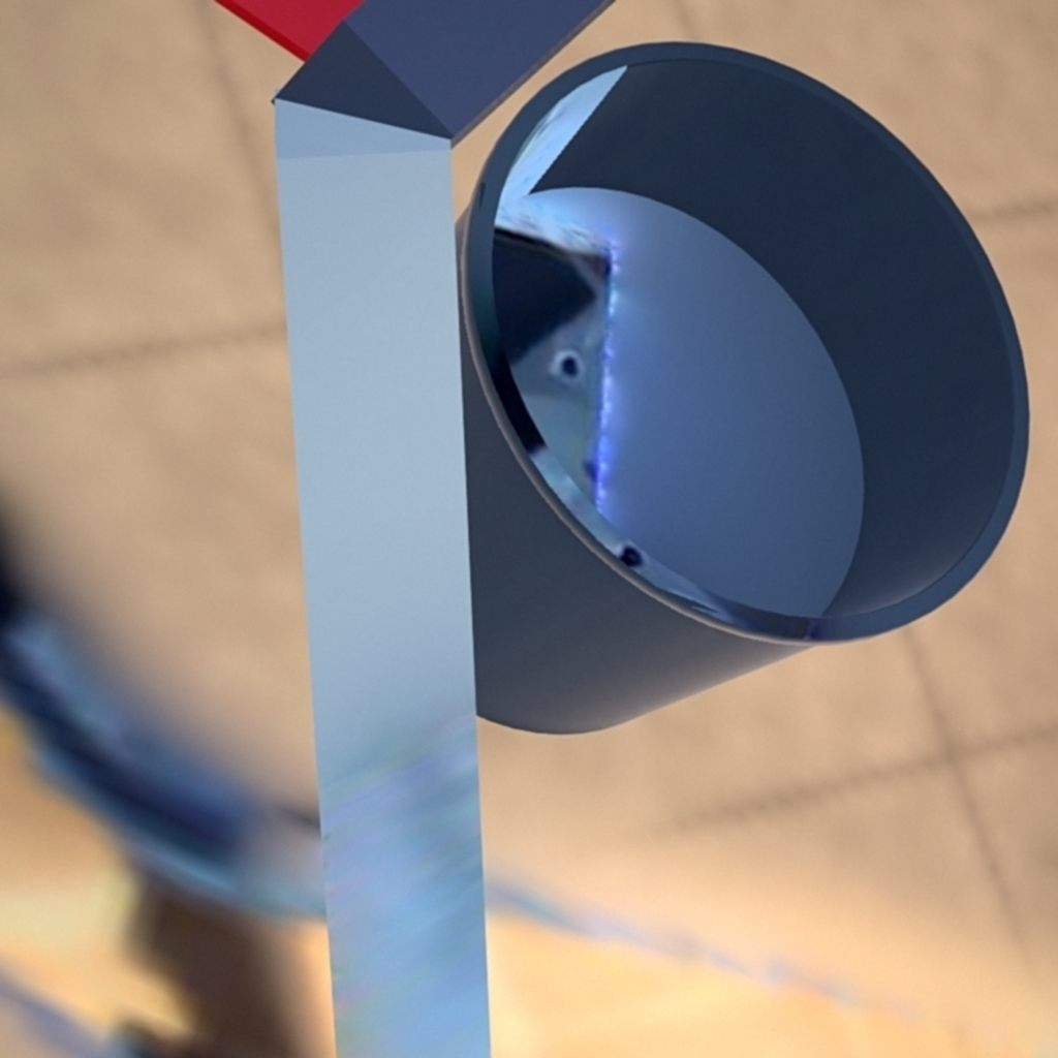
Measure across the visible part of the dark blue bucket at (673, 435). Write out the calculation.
Real span ≈ 29.8 cm
Edges: (730, 47), (757, 669)
Apparent span = √((757 - 730)² + (669 - 47)²) = 623 px
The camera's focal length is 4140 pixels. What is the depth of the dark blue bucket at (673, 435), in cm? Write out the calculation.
Distance = focal length × real span / apparent span = 4140 × 29.8 / 623 = 198.0 cm
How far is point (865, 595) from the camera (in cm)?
196.5
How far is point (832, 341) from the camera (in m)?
2.053
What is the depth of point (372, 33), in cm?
154.2
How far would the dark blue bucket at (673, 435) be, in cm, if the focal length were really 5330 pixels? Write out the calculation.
Distance = focal length × real span / apparent span = 5330 × 29.8 / 623 = 255.0 cm
